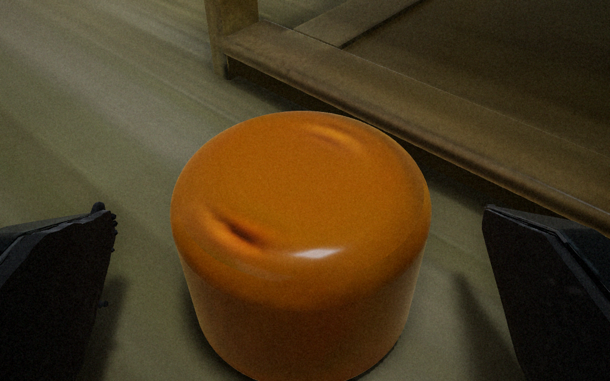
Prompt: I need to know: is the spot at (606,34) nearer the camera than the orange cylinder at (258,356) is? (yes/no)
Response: no

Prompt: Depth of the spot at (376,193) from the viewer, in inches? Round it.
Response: It's roughly 3 inches from the lens.

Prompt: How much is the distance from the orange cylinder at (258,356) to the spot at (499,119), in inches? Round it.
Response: Roughly 4 inches.

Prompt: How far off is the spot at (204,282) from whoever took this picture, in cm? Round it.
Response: 8 centimeters or so.

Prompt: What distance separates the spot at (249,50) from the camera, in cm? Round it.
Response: Maybe 17 centimeters.

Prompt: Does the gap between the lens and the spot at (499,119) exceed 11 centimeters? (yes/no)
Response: yes

